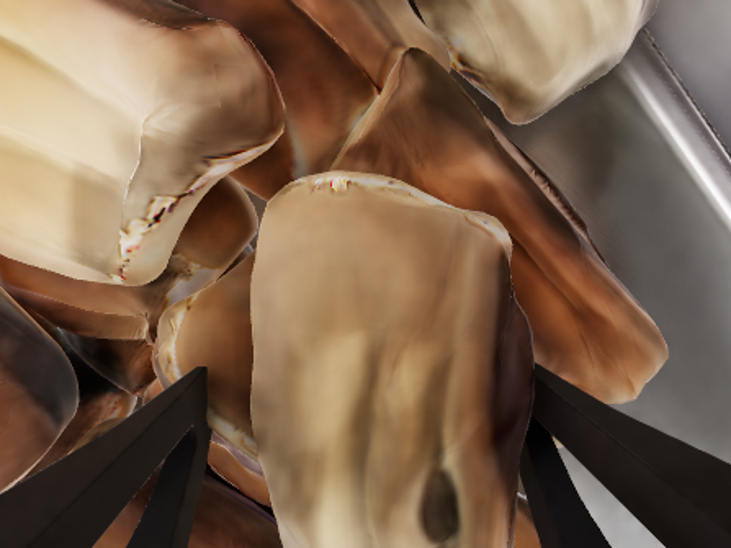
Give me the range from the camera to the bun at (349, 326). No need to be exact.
0.09 meters
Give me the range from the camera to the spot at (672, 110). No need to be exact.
0.18 meters
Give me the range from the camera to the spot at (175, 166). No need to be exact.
0.08 meters
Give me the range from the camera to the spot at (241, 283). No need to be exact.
0.12 meters
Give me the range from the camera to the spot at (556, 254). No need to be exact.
0.11 meters
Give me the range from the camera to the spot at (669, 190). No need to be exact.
0.19 meters
